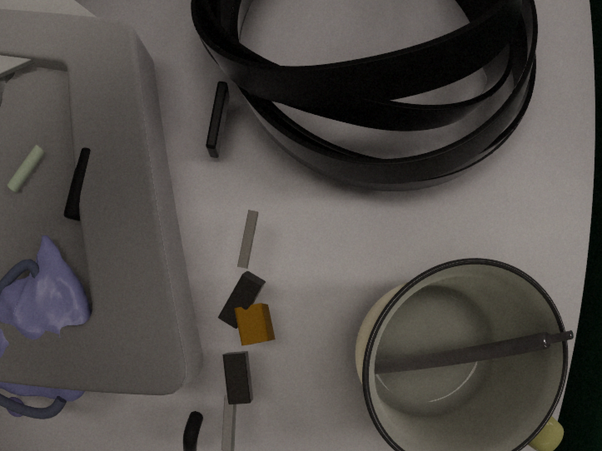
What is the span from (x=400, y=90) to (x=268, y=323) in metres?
0.14

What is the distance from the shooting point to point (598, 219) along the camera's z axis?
0.32 metres

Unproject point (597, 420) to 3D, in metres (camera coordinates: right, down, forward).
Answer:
(0.196, 0.135, 0.265)

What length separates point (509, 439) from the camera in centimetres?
19.6

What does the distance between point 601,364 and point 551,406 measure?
0.415 ft

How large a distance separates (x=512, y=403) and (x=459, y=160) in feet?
0.42

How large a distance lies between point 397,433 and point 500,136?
0.17 meters

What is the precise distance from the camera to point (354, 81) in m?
0.21

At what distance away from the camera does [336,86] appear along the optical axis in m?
0.22

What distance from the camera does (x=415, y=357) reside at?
0.25m

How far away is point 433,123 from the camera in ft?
0.83

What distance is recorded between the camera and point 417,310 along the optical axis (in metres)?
0.28

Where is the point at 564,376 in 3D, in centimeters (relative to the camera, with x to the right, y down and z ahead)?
(12.0, 7.2, 19.3)

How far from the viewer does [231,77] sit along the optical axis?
0.833 feet
